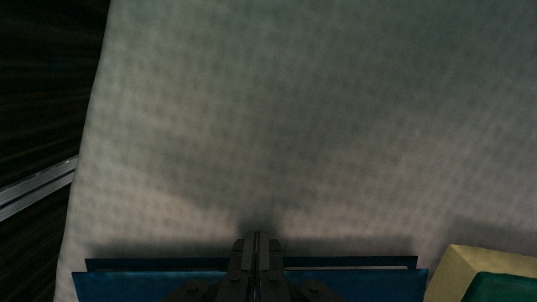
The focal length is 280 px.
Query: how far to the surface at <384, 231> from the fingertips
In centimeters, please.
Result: About 8.2 centimetres straight-line.
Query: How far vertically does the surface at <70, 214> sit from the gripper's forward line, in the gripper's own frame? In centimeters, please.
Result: Just 1.5 centimetres up.
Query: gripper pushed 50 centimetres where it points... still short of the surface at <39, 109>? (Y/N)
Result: N
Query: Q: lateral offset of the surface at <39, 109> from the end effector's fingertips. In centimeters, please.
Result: That's 33.6 centimetres to the left.
